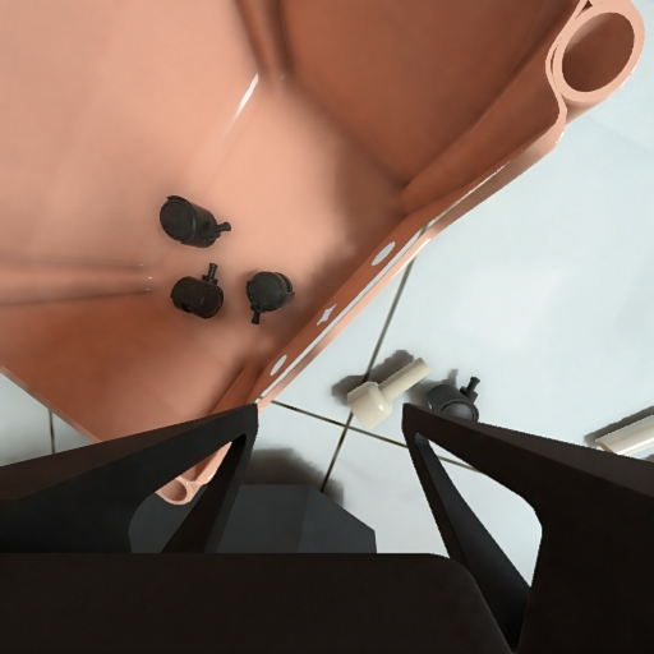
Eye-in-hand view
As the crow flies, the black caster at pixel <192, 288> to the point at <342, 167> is 0.177 m.
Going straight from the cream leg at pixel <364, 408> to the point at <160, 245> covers 0.270 m.
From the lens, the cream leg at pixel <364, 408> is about 0.195 m away.
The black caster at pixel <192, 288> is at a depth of 0.188 m.
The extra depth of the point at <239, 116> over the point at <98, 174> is 0.031 m.
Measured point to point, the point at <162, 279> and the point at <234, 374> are 0.133 m apart.
